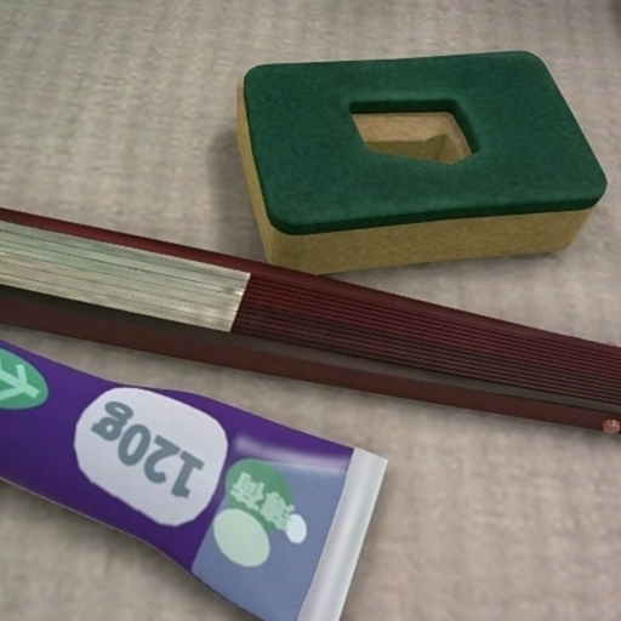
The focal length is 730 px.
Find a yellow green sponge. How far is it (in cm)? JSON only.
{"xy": [319, 199], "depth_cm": 21.4}
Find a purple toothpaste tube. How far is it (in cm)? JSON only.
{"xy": [268, 507], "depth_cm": 18.5}
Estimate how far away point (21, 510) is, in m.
0.193
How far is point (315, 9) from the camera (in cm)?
30.9
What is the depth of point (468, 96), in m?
0.242
